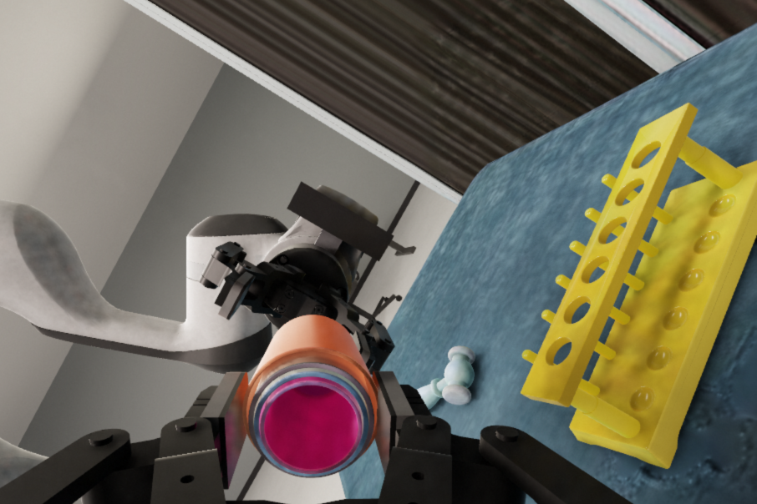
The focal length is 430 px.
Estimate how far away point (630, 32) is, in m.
0.53
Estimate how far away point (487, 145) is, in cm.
102.7
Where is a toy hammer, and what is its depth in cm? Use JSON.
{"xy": [429, 393], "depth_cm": 58.6}
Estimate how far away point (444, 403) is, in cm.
58.4
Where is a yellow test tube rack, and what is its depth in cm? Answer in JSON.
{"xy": [700, 220], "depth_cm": 32.8}
